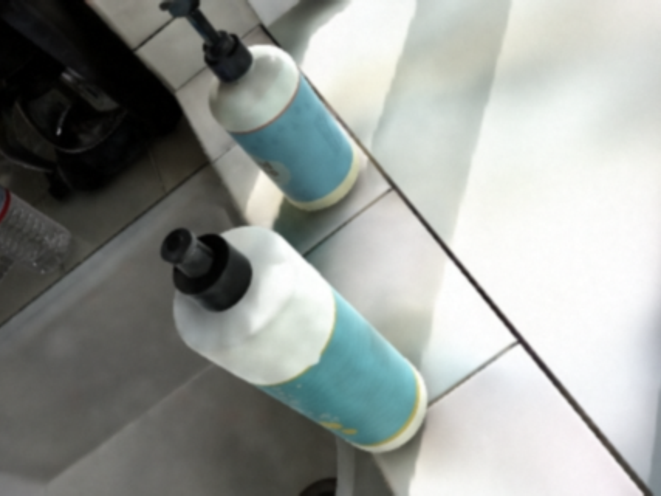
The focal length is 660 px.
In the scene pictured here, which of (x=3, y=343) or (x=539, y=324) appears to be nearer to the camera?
(x=539, y=324)

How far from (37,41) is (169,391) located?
491mm

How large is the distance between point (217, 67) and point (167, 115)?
39.6 cm

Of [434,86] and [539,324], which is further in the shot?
[434,86]

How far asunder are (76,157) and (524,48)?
54.0 centimetres

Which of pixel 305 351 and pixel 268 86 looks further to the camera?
pixel 268 86

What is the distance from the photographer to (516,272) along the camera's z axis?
0.415 meters

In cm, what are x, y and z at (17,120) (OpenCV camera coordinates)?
(-47.0, -19.2, 98.8)

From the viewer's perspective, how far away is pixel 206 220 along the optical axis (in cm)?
74.6

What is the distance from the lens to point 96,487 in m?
0.906

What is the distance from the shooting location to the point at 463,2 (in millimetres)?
550

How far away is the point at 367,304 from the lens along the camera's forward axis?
17.88 inches

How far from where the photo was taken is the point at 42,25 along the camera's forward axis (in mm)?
640

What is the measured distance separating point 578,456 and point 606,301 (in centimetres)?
8.9

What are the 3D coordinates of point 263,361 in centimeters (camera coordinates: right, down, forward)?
(-2.8, 4.7, 27.5)

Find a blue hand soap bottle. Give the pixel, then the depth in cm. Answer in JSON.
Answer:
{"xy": [282, 146], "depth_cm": 44.8}

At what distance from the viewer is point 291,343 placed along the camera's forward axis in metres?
0.275

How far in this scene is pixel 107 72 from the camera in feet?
2.313

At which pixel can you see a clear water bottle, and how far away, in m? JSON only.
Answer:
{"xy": [23, 237], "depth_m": 0.723}
